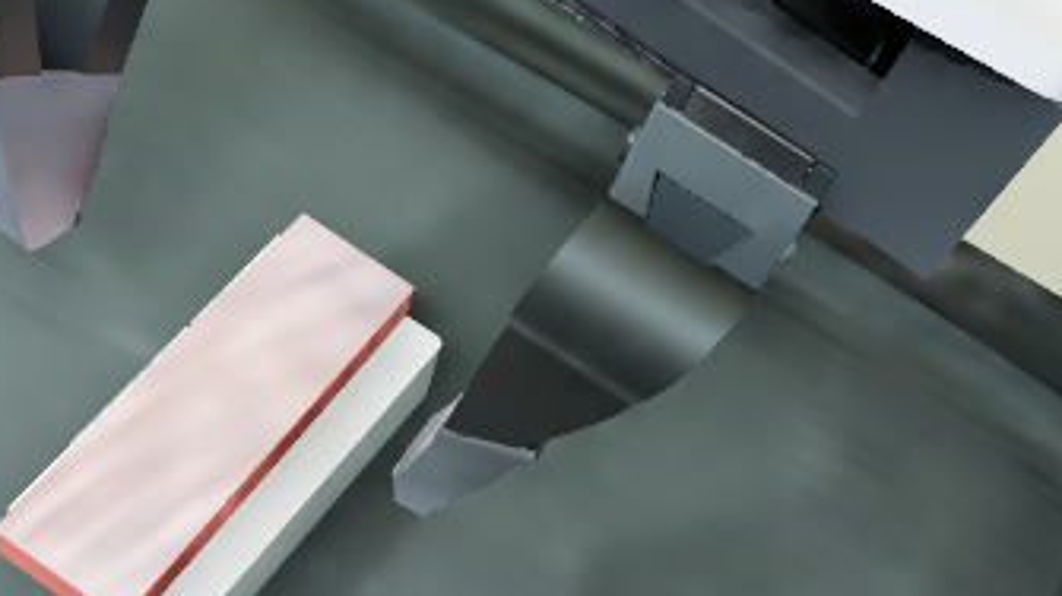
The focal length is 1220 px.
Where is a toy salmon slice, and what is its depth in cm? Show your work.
Position in the image: (93, 511)
Endpoints: (54, 589), (353, 247)
Span in pixels = sqrt((353 - 54)^2 + (589 - 247)^2) = 454 px
Physical span ≈ 7.5 cm
Distance = focal length * physical span / span in pixels = 1220 * 7.5 / 454 = 20.2 cm
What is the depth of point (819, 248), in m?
0.29
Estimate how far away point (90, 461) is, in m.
0.19
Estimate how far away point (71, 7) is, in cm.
18.0
